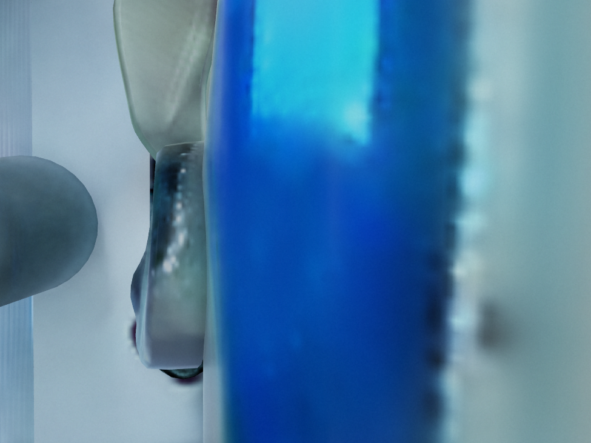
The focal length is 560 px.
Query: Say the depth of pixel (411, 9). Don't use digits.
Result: eighty-three millimetres
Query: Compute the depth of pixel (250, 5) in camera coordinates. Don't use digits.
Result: one hundred two millimetres
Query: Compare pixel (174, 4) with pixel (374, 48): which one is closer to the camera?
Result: pixel (374, 48)
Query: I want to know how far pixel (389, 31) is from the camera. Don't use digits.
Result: eighty-four millimetres
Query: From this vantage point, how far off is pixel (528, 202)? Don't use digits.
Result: eighty millimetres
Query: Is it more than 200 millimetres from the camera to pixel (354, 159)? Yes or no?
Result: no
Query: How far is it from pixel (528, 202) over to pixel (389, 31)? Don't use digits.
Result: thirty-three millimetres
